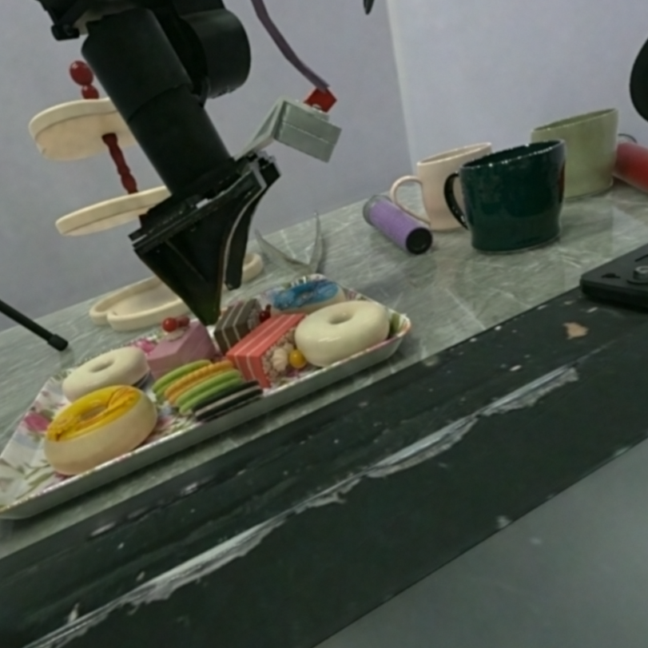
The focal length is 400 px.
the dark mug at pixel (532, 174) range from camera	37 centimetres
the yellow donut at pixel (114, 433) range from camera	24 centimetres
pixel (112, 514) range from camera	20 centimetres
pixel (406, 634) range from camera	12 centimetres
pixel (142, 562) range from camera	17 centimetres
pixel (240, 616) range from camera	13 centimetres
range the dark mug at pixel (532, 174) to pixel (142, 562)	40 centimetres
